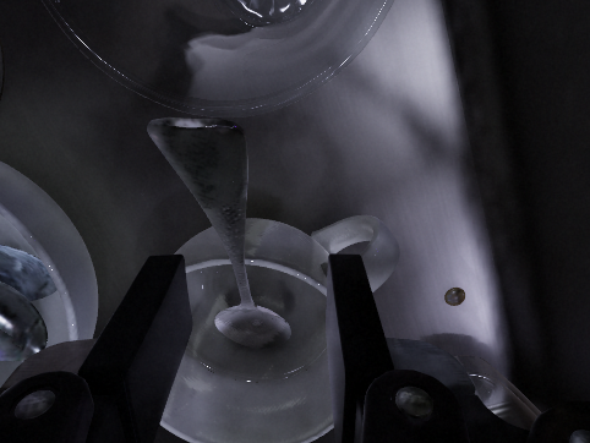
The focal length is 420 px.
> Distance, the metal spoon at (207, 165) to the point at (157, 156), in mm?
About 143 mm.
> Looking at this photo, what's the depth of the metal spoon at (207, 165), in mm?
It's about 100 mm away.
> Give me the depth of the point at (190, 408). (in mm)
The depth is 215 mm.
